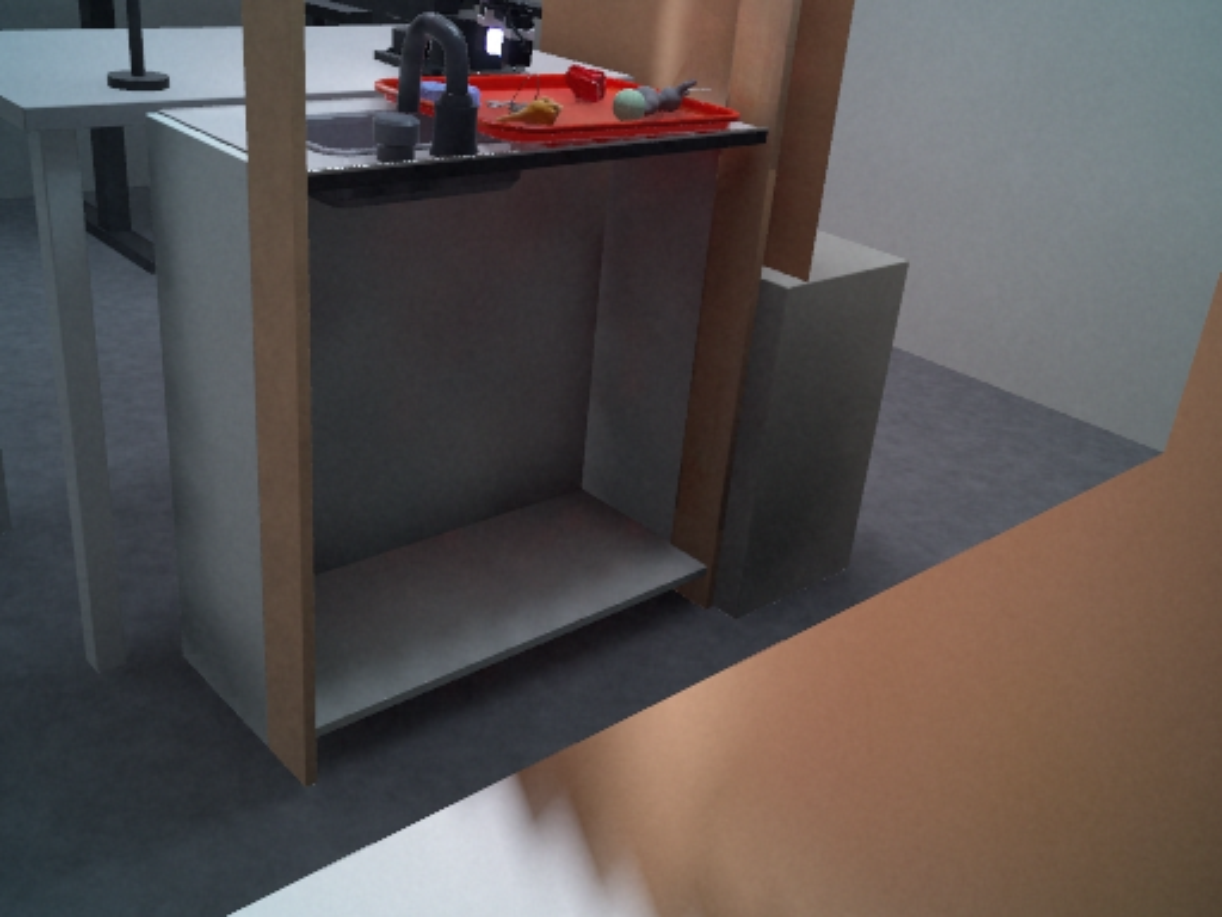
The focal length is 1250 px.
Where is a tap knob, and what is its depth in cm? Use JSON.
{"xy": [390, 130], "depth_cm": 126.4}
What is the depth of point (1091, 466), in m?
2.58
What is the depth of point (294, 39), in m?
1.14
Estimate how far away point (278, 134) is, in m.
1.19
